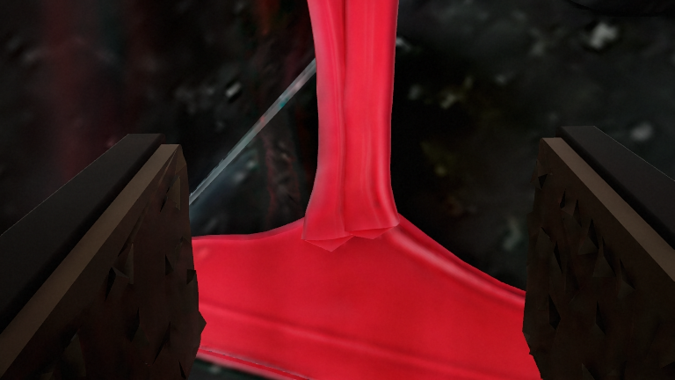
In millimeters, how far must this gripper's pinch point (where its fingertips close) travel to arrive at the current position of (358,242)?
68

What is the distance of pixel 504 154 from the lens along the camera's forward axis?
0.558 ft

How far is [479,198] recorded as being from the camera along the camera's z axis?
0.169 m

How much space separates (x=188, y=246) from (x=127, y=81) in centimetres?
8.9

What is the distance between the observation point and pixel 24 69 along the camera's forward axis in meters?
0.137

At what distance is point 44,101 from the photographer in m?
0.145

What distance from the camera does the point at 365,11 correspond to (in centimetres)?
12.8

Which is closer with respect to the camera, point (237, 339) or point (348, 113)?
point (348, 113)

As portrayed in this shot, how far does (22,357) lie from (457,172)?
0.143 m

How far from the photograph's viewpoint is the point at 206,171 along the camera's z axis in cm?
19.4

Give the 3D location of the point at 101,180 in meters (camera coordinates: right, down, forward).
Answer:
(-0.021, -0.001, 0.063)

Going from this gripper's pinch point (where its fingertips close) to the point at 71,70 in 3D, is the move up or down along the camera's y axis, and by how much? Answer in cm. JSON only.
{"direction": "up", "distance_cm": 3.0}

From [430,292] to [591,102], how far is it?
61 mm

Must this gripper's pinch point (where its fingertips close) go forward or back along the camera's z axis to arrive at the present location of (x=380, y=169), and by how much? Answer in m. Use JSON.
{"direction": "forward", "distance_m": 0.057}

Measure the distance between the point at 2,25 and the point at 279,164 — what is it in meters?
0.081

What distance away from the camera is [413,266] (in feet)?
0.479

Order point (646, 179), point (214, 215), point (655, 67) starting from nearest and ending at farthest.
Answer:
point (646, 179) < point (655, 67) < point (214, 215)

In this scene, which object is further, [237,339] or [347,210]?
[237,339]

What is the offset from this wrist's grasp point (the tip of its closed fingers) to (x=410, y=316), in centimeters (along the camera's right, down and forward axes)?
(1.3, 2.1, 7.0)

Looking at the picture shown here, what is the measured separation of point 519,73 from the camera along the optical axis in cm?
17.4

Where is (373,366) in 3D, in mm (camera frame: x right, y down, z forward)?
(8, 39, 157)

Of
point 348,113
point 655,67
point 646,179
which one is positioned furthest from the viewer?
point 655,67

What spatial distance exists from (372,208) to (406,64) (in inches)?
2.40

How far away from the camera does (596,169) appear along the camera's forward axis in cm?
6.4

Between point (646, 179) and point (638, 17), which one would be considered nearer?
point (646, 179)

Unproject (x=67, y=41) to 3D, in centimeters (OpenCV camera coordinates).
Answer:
(-5.3, -2.9, 14.0)

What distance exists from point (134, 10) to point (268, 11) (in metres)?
0.036
